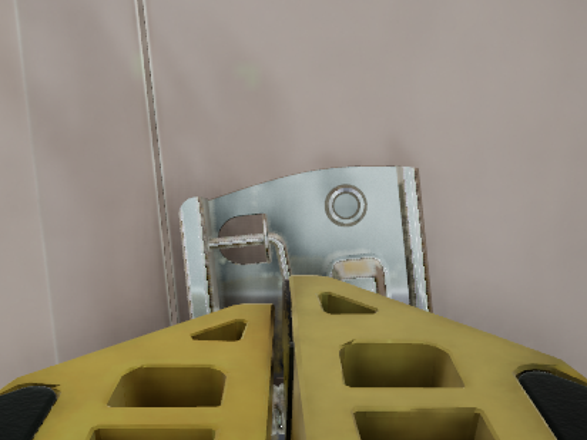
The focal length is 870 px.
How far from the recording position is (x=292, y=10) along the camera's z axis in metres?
0.127

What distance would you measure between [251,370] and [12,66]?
0.068 meters

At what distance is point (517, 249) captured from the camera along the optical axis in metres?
0.128

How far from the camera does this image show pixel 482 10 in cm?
12.8

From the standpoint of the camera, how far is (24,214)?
0.127 m

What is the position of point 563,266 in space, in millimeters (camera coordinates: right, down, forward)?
(39, 7, 128)

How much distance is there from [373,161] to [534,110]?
0.024 metres

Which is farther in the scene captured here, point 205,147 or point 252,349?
point 205,147

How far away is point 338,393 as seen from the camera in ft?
0.240

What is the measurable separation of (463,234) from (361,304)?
0.040 metres

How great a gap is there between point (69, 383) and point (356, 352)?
1.08 inches

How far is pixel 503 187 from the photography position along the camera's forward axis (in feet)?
0.419

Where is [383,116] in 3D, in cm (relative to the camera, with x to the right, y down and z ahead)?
(1.3, -1.5, 12.7)

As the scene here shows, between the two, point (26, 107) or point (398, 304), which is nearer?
point (398, 304)

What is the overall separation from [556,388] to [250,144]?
65 mm

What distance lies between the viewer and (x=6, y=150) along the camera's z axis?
12.7 cm

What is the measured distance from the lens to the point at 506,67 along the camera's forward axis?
0.419 feet

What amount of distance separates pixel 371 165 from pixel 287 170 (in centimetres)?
1.2

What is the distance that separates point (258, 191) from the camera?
127 millimetres

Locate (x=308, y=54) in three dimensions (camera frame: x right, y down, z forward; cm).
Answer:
(0.2, -2.4, 12.7)
